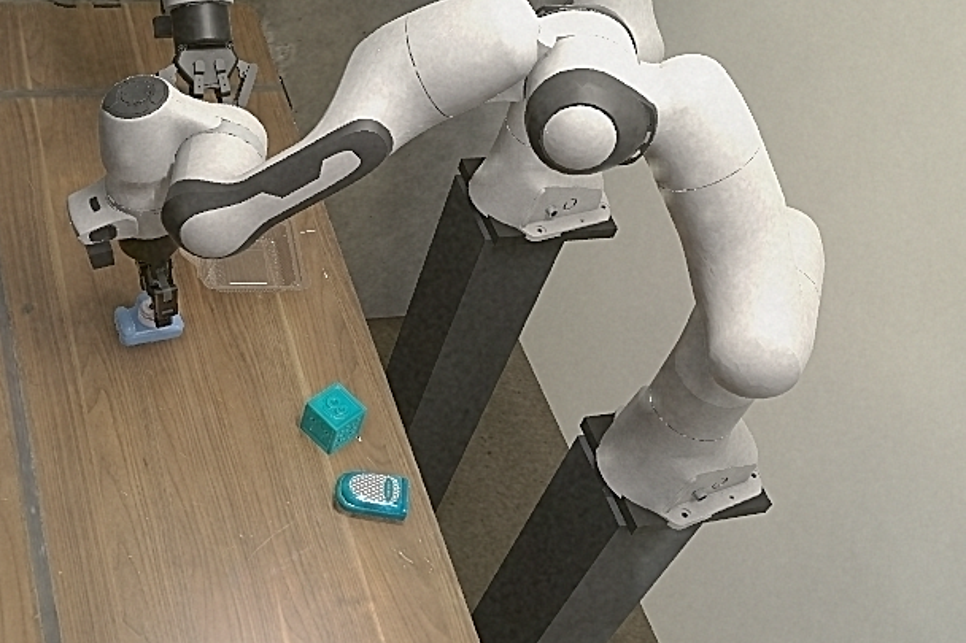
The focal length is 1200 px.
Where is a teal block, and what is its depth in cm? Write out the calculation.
Position in the image: (334, 407)
Endpoints: (311, 439), (354, 397)
Span in the image = √((354 − 311)² + (439 − 397)²) = 60 px
True span ≈ 7.6 cm
Distance from the camera = focal length × true span ÷ span in the image = 1200 × 7.6 ÷ 60 = 152.0 cm
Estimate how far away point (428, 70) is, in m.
1.145
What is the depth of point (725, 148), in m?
1.150
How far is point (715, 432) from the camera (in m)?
1.411
